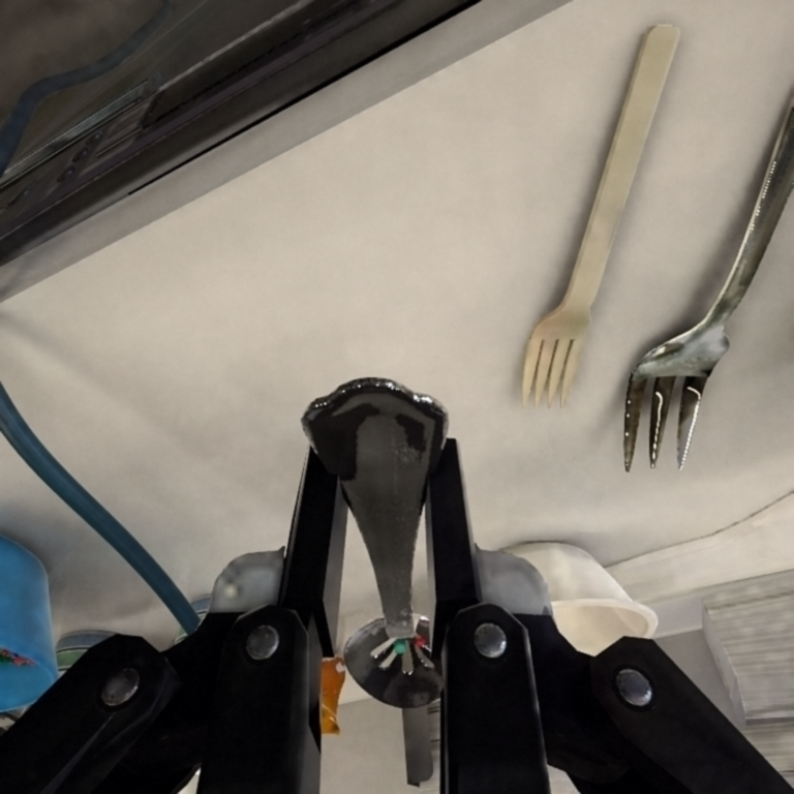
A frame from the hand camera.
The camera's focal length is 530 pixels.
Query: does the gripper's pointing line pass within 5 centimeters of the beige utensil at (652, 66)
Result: No.
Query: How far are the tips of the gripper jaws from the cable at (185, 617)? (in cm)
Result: 18.2
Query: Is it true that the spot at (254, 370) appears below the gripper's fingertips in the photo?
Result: No.
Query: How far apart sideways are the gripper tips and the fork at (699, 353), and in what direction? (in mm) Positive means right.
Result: 141
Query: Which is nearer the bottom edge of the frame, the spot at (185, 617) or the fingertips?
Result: The spot at (185, 617).
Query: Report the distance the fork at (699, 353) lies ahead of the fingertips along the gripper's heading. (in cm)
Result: 11.7
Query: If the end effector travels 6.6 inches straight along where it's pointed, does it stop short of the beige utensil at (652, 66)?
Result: No.
